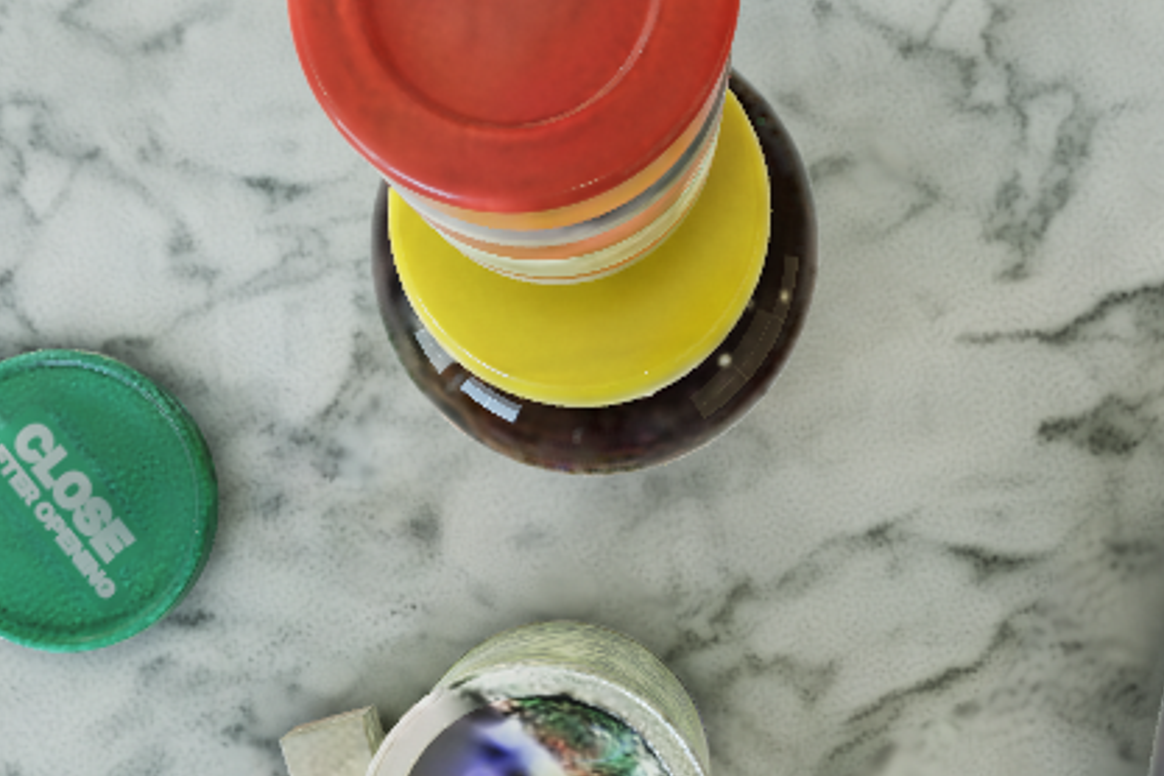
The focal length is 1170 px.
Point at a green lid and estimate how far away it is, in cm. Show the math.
Location: (26, 501)
Opposite edges: (66, 348), (66, 653)
Apparent size = 653 - 348 = 305 px
Real size ≈ 8.6 cm
Distance from the camera = focal length * real size / apparent size = 1170 * 8.6 / 305 = 33.0 cm
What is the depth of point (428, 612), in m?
0.333
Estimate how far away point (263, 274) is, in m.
0.331
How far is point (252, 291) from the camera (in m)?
0.331
